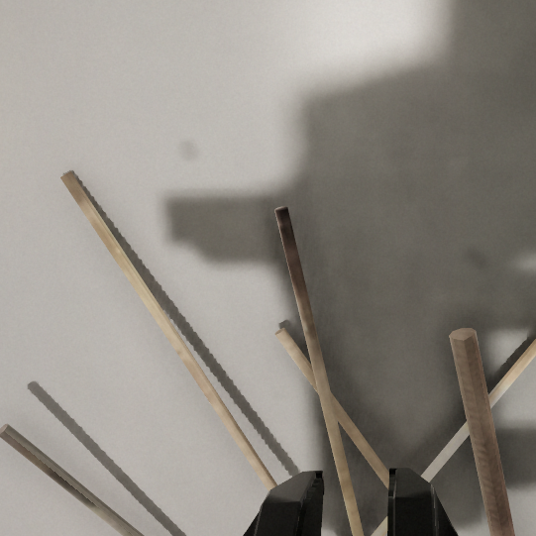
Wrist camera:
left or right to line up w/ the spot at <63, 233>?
left
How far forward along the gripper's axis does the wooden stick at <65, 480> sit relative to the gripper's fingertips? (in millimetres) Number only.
38
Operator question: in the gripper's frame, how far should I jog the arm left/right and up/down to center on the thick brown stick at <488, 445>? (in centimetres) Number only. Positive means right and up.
[3.6, -2.0]
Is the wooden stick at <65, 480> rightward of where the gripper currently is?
no
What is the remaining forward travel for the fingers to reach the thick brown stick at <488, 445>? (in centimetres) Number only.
4.2
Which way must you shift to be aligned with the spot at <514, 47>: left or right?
right
